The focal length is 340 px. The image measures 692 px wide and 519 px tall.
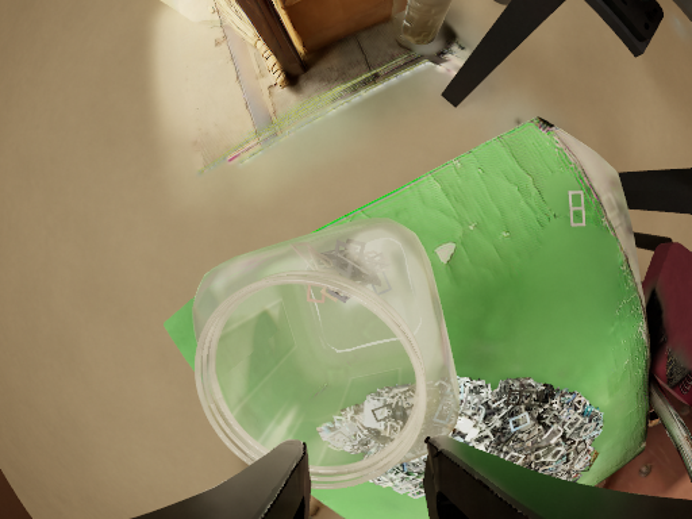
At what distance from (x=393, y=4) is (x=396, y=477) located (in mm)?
852

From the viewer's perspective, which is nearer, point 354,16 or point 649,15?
point 649,15

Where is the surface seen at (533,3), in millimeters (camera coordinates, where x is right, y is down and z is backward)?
(209, -286, -267)

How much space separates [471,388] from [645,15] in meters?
0.392

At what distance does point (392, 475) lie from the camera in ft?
1.005

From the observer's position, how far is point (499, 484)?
35 millimetres

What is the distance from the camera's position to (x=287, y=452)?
55 millimetres

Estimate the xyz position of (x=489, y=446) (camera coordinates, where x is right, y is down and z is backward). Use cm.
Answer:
(13.5, 17.5, -26.9)

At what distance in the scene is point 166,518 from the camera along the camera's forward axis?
0.080ft

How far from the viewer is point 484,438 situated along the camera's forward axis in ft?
0.891

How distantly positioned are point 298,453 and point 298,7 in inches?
25.46

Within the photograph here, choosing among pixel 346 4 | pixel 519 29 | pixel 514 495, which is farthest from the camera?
pixel 346 4

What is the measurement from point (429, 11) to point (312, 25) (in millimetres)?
227

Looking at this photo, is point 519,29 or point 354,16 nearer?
point 519,29

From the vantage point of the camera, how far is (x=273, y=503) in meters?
0.034

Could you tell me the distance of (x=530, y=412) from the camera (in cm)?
26.4

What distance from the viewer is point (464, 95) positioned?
0.605 meters

